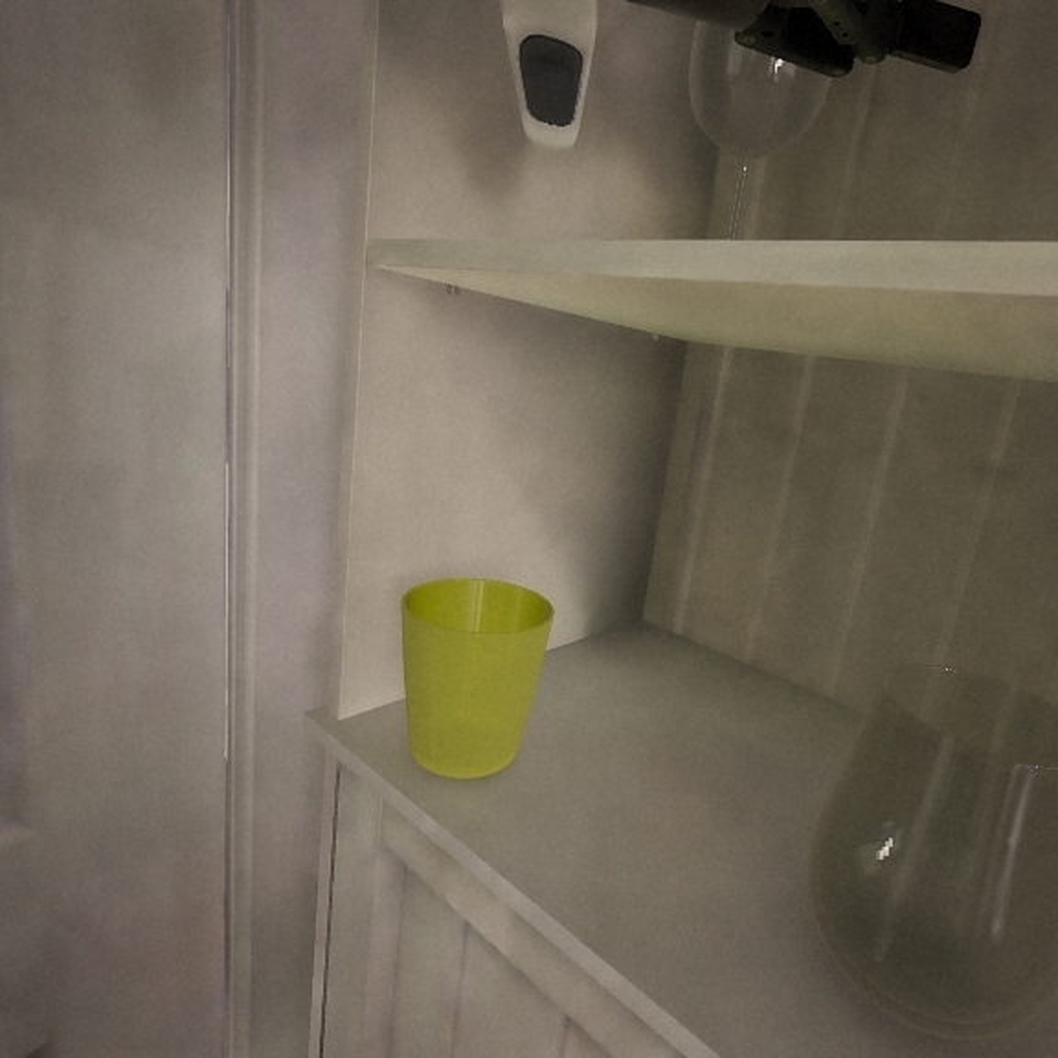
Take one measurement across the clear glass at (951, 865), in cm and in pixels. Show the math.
Actual size ≈ 12.5 cm
Edges: (900, 1021), (1012, 685)
Apparent size = √((1012 − 900)² + (1021 − 685)²) = 354 px
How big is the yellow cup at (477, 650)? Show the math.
Actual size ≈ 10.4 cm
Edges: (477, 579), (477, 776)
Apparent size = 776 − 579 = 197 px
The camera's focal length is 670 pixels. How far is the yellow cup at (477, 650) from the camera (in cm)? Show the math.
Distance = focal length × actual size / apparent size = 670 × 10.4 / 197 = 35.4 cm
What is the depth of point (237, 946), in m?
0.561
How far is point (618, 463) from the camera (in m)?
0.504
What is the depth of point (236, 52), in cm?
40.9
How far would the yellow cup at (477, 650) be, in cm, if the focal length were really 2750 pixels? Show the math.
Distance = focal length × actual size / apparent size = 2750 × 10.4 / 197 = 145.2 cm
